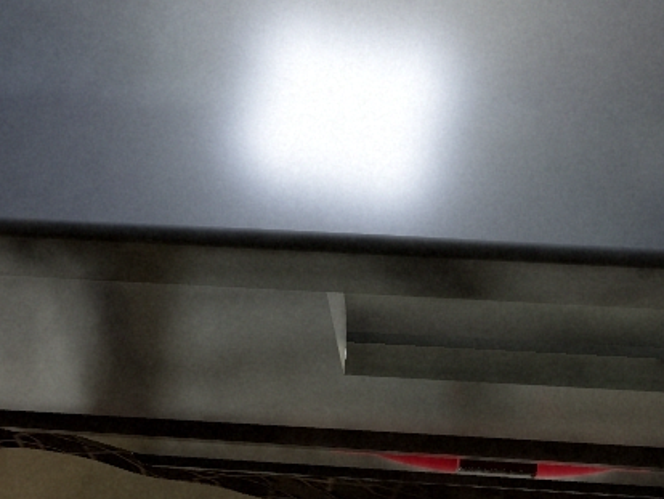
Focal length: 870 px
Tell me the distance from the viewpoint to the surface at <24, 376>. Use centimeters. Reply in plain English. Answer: The z-distance from the camera to the surface at <24, 376> is 17.4 centimeters.
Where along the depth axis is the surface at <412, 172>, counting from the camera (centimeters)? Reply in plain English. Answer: The z-distance from the camera to the surface at <412, 172> is 7.2 centimeters.
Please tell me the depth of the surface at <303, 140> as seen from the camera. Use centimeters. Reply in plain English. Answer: Along the camera's viewing axis, the surface at <303, 140> is 7.3 centimeters out.
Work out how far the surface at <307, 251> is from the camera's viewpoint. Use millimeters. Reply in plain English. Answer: Relative to the camera, the surface at <307, 251> sits at a depth of 71 millimeters.
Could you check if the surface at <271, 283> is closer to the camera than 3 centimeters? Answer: Nope
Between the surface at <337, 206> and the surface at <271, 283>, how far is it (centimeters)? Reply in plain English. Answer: A string stretched from the surface at <271, 283> to the surface at <337, 206> would measure 1.4 centimeters.
